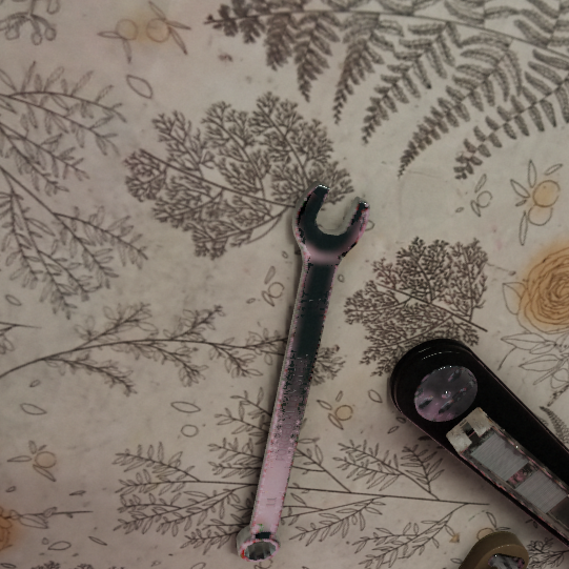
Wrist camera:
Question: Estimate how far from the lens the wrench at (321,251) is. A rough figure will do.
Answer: Somewhere near 10in.

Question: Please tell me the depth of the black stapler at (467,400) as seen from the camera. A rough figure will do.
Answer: Looks like 12in.

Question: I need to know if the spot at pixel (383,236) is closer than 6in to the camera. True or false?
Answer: False

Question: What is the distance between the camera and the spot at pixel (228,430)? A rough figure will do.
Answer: About 12in.

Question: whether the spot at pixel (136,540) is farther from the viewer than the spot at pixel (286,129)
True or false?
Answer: True

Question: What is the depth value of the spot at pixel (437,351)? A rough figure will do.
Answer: That's 12in.

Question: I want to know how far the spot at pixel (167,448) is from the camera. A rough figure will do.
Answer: About 12in.

